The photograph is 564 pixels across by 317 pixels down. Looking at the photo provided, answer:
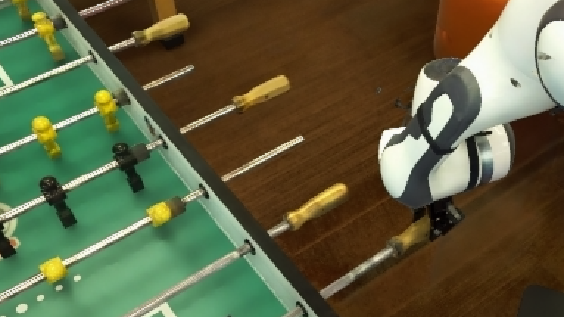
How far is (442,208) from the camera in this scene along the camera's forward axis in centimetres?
104.0

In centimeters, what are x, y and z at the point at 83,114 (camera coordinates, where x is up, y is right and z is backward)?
(8.3, -37.3, -135.2)

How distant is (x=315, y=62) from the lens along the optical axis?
268.0 centimetres

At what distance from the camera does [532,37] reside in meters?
0.591

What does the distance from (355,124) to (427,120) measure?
1.699 metres

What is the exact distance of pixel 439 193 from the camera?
84.0 cm

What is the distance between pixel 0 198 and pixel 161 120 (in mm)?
333

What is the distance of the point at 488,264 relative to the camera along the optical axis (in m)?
2.007

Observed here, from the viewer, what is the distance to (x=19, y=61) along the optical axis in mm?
1597

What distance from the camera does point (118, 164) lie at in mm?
1260

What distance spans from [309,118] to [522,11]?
188.4 cm

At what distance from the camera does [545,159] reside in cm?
227.3

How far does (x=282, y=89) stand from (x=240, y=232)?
358 mm

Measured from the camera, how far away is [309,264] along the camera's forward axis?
6.743ft

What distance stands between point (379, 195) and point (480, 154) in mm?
1392

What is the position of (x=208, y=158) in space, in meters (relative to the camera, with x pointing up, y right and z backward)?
(-0.002, -0.247, -2.373)

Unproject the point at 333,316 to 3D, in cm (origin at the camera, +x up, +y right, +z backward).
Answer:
(-23.6, 7.7, -99.4)

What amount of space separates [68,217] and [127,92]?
27.1 cm
